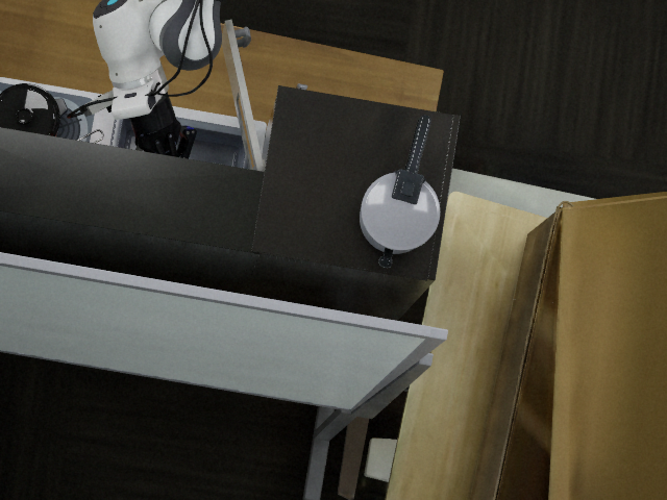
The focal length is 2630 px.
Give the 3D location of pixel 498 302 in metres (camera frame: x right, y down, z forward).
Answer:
(0.315, 0.100, 5.014)

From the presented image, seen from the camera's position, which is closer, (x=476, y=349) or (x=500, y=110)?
(x=476, y=349)

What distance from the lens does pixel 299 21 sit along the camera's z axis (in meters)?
5.691

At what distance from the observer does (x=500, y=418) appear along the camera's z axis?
15.722 ft

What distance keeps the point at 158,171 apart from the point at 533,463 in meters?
0.855

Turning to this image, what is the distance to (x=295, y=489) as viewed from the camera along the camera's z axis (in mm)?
5545

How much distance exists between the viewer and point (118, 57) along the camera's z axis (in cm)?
431.1

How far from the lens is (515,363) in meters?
4.769

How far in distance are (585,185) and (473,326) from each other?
79.6cm

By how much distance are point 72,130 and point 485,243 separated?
2.756ft

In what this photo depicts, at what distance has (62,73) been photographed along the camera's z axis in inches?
207.67

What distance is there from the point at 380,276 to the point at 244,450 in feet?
4.072

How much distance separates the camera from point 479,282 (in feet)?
16.458

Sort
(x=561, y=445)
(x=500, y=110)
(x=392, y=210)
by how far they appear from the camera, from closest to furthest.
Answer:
(x=392, y=210) → (x=561, y=445) → (x=500, y=110)

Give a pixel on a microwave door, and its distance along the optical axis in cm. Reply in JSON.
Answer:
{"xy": [242, 97], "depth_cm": 439.9}

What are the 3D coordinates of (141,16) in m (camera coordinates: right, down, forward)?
(-0.315, -0.383, 4.312)

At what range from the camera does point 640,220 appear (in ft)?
15.351

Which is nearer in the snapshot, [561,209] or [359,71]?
[561,209]
